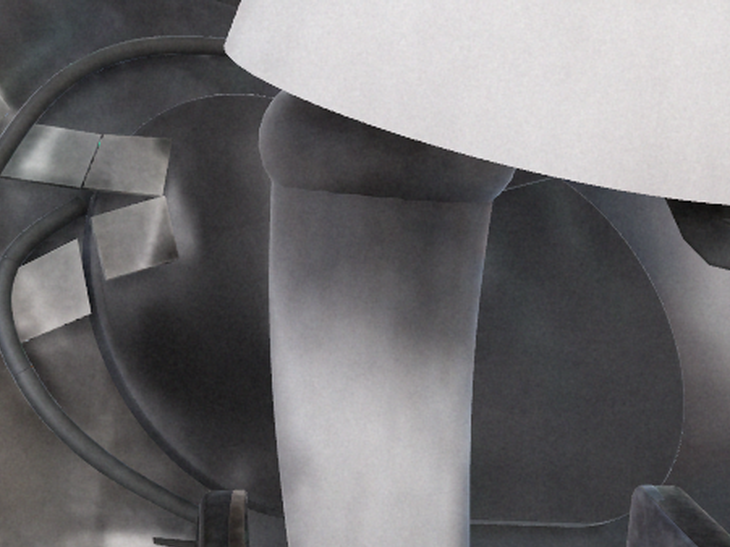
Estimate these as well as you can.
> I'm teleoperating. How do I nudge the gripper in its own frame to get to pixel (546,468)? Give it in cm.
5.3 to the right, 3.6 down and 11.3 forward
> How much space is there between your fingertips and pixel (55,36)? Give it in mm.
162
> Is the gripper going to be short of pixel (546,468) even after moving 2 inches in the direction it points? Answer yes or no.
Yes
